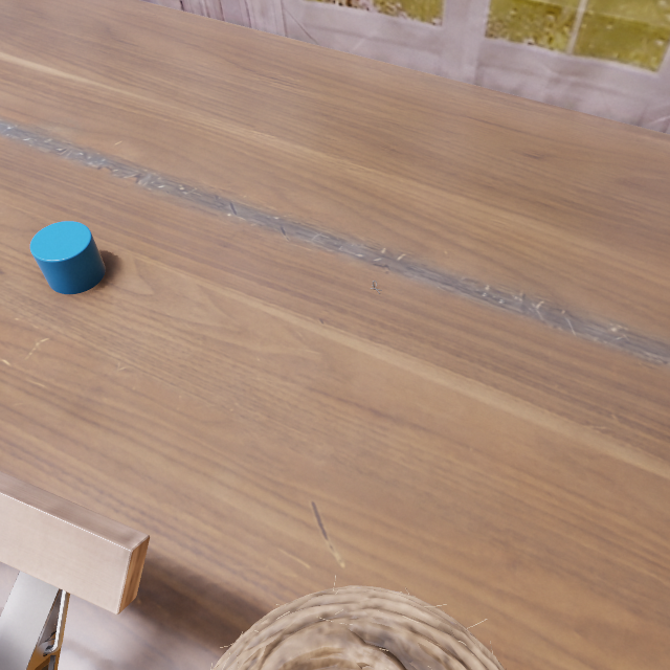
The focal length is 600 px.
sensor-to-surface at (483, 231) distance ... 457mm
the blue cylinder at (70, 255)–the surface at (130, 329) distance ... 61mm
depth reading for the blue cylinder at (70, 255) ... 394mm
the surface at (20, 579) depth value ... 220mm
